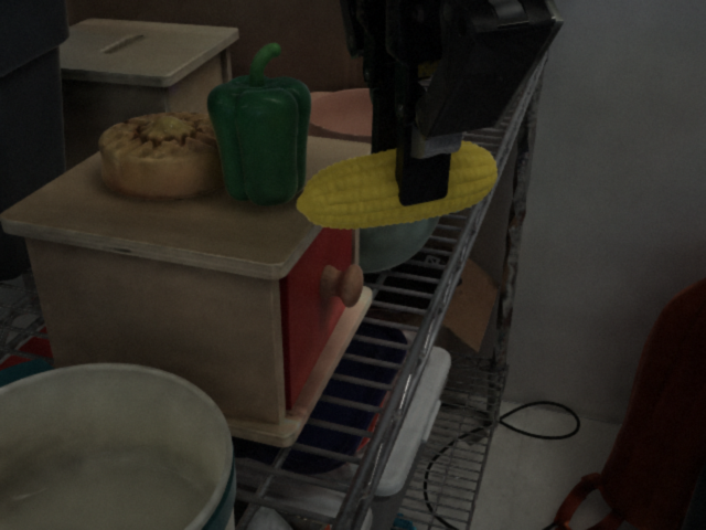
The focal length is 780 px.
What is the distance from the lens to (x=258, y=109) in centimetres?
35.5

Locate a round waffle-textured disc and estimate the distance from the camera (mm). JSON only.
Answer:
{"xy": [131, 156], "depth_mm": 384}

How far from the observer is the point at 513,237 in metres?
1.245

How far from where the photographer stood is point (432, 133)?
0.891ft

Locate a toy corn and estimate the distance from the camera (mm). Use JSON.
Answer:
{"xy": [364, 179], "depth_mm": 315}

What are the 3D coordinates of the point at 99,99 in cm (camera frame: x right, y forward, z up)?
(-19.5, 60.2, 12.7)

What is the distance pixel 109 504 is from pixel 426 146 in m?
0.218

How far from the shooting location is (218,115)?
36.5 cm

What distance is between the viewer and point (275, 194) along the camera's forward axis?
0.380 meters

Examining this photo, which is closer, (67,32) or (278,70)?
(67,32)

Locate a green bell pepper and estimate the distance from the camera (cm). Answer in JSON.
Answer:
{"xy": [256, 105], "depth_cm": 35.5}

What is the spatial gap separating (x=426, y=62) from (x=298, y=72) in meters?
0.479

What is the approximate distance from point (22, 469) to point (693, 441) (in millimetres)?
991

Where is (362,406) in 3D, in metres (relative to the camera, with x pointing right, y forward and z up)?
(0.005, 0.425, -0.077)

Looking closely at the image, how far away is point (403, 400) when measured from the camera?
450 millimetres

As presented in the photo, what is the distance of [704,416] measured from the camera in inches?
43.09

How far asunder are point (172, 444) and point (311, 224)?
0.123m

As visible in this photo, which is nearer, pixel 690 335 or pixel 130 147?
pixel 130 147

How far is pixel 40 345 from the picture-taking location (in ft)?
2.330

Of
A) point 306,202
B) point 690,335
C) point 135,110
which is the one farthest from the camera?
point 690,335
